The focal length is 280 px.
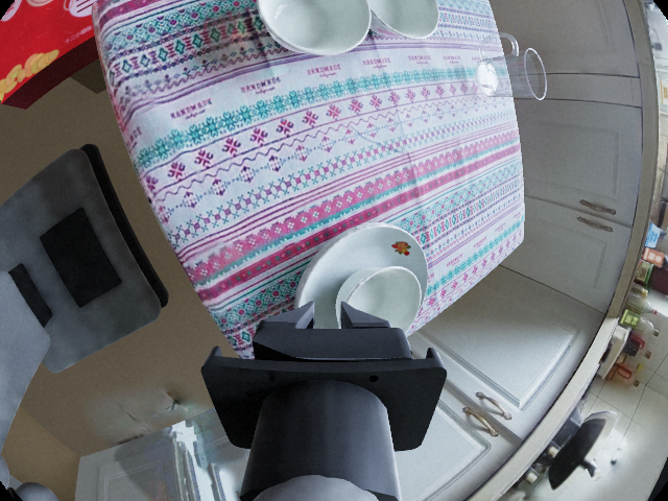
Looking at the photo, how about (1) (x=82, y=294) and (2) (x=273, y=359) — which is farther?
(1) (x=82, y=294)

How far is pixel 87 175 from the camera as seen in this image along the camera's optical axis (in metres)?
0.426

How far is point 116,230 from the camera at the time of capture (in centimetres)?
50.7

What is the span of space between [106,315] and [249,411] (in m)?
0.656

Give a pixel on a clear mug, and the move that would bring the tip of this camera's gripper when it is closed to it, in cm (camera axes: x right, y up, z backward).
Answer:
[528,71], offset (30.7, 32.1, -9.0)

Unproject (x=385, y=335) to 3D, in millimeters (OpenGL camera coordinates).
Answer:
(23, -38, -119)

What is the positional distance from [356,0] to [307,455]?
32.7 cm

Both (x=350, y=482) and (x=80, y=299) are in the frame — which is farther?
(x=80, y=299)

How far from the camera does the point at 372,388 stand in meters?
0.102

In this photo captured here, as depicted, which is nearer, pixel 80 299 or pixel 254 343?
pixel 254 343

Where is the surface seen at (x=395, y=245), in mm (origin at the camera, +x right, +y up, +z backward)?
(72, 6, -326)

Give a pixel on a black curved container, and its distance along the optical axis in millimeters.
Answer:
(554, 473), 452 millimeters

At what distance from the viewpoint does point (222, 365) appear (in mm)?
99

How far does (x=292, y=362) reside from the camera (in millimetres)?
103

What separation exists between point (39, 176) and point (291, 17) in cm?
62.9

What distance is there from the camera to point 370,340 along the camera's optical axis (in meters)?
0.117

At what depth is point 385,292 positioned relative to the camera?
1.110 feet

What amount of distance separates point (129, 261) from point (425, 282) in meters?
0.622

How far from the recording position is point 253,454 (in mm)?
77
